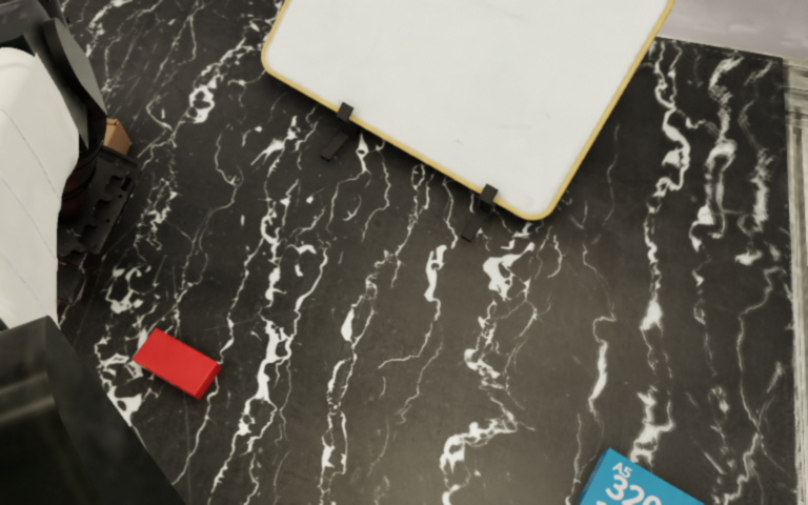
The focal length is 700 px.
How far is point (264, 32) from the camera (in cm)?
69.6
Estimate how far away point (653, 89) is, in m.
0.67
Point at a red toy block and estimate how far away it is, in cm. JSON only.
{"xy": [196, 371], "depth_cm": 52.2}
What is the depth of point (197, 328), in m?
0.55
